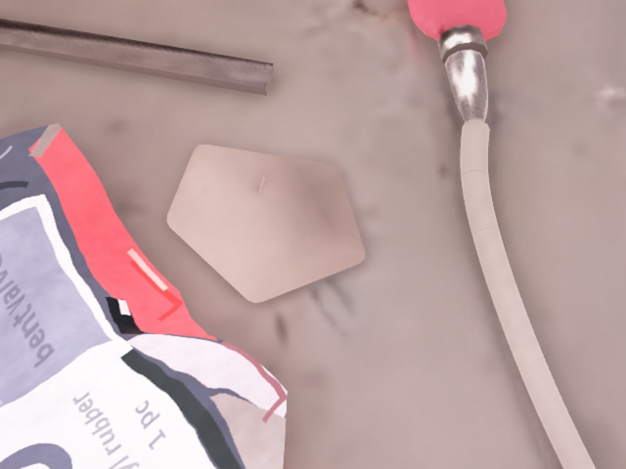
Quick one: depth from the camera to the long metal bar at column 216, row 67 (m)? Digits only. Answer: 1.33
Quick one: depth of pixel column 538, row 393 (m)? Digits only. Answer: 1.21
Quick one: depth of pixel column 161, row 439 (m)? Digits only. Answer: 1.18
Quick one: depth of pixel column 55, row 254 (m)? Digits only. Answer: 1.24
